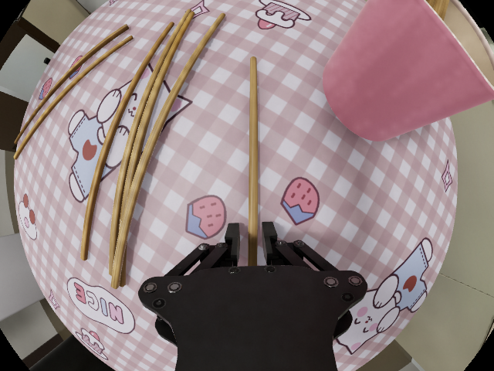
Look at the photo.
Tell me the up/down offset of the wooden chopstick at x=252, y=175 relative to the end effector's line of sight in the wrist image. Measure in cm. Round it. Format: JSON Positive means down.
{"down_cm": -4}
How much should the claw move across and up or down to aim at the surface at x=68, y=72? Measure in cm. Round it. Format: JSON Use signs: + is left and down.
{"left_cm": 21, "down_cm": -16}
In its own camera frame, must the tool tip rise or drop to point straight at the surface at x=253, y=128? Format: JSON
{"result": "up"}
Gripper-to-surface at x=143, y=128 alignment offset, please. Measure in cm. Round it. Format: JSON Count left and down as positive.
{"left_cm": 8, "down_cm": -7}
